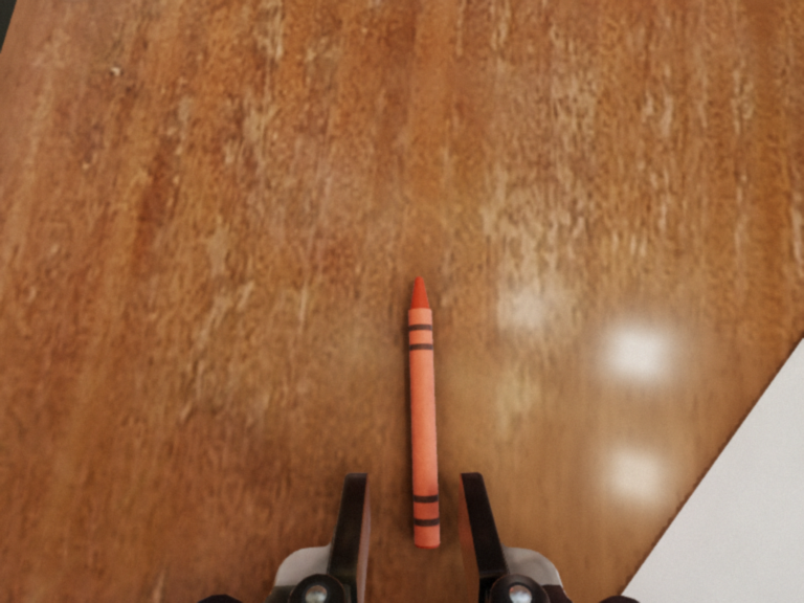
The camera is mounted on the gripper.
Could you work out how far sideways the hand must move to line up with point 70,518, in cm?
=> 11.2 to the left
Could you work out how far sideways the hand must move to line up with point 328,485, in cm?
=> 2.8 to the left
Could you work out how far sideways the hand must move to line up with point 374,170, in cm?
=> 1.4 to the left
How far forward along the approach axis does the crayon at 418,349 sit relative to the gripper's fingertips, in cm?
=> 2.6
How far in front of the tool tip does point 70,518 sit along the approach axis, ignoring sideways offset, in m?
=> 0.007
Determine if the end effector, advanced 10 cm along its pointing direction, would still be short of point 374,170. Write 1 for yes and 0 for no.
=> 0
